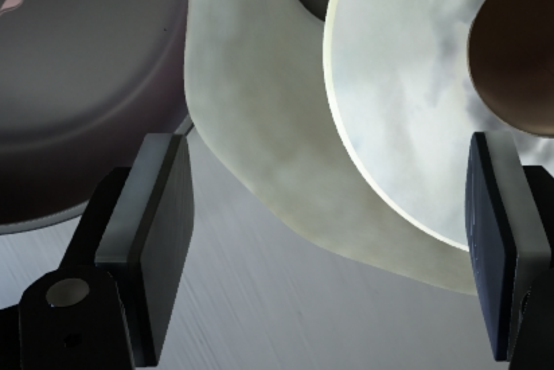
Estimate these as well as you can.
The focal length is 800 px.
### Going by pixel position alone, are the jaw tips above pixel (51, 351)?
yes

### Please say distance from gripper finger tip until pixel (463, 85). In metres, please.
0.050

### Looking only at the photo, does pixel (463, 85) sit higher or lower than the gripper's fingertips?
higher

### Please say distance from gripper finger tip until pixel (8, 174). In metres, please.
0.382

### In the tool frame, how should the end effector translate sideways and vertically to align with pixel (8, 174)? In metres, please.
left by 0.197, down by 0.183

